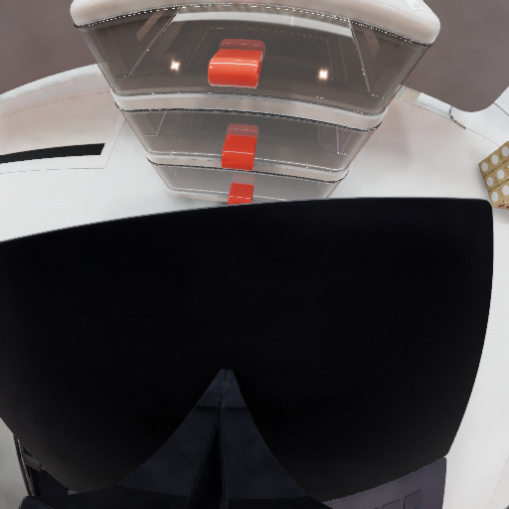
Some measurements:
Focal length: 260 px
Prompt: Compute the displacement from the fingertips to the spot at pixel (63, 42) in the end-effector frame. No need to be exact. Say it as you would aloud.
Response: Left twenty-one centimetres; up twenty-six centimetres; forward seventeen centimetres.

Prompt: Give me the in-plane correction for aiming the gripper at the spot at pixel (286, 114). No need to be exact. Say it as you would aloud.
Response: Right two centimetres; up ten centimetres.

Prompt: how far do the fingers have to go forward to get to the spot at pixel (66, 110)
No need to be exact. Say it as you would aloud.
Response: Twenty centimetres.

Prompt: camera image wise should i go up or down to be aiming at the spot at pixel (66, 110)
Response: Up.

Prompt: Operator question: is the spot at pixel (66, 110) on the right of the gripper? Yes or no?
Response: No.

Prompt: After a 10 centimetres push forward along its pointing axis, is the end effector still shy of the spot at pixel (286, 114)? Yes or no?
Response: No.

